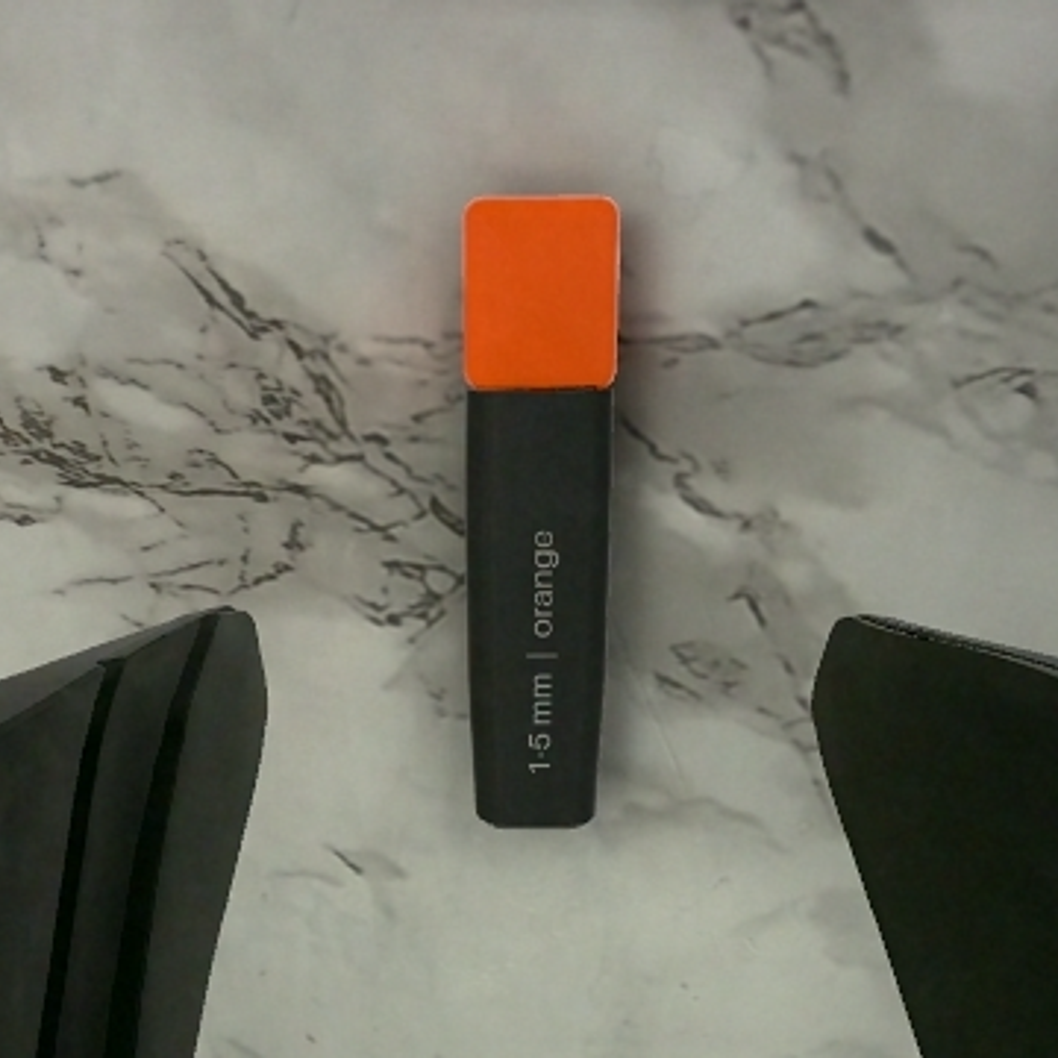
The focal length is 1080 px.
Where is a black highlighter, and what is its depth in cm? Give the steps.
Position in the image: (559, 592)
Edges: (539, 387), (539, 828)
Span in pixels = 828 - 387 = 441 px
Real span ~ 7.4 cm
Depth = focal length * real span / span in pixels = 1080 * 7.4 / 441 = 18.1 cm
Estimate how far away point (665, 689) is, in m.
0.193
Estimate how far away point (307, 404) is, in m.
0.184
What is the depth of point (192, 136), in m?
0.175
